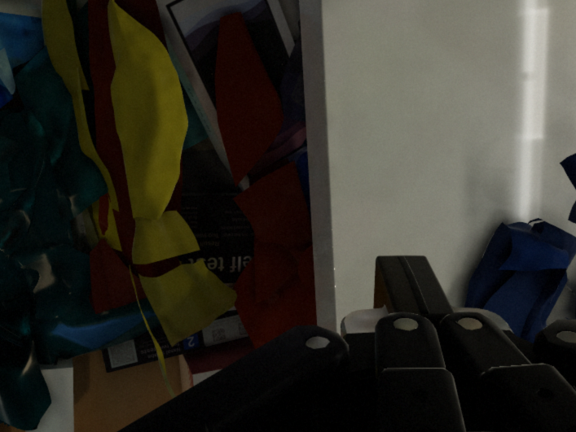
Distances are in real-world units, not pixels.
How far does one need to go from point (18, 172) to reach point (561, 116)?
16.23 inches

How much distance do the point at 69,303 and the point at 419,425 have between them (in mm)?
465

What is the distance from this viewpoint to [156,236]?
45.7cm

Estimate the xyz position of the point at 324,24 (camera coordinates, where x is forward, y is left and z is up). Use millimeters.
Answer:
(409, -24, 121)

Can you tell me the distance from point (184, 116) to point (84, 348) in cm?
22.9

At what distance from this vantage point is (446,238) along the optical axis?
47.0 centimetres

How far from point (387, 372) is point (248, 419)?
0.078 feet

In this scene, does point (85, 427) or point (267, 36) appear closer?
point (267, 36)

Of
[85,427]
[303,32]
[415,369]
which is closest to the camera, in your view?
[415,369]

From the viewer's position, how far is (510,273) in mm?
473

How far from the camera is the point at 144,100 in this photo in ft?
1.444

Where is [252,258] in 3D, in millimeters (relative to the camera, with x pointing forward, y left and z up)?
(564, 31, -38)

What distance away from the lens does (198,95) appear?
520 millimetres

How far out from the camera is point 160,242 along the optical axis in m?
0.458

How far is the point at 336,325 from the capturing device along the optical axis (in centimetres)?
45.2

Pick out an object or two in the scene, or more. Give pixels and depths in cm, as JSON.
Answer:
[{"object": "dark teal sheet", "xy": [17, 186], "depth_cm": 48.4}, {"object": "yellow strip", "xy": [150, 164], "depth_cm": 44.3}]

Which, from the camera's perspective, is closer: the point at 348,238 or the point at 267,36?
the point at 348,238

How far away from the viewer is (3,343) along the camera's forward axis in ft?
1.666
